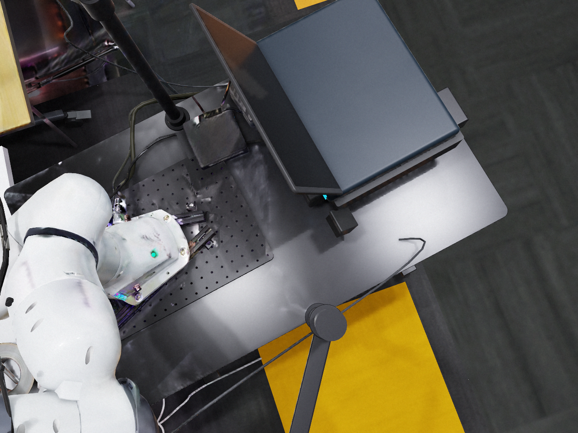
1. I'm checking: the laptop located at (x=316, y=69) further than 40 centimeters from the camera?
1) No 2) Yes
2
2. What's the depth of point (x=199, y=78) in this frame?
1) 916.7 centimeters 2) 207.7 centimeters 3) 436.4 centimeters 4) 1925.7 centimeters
2
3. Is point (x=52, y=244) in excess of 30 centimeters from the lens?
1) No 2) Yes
2
